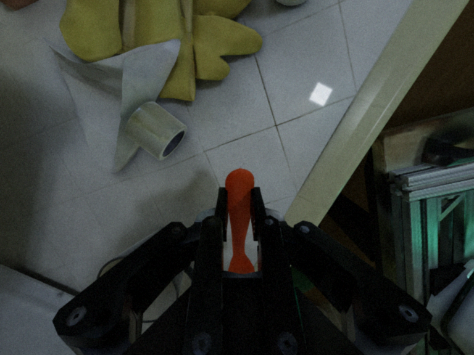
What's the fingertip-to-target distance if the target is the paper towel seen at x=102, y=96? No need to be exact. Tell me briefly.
Looks like 10 inches.
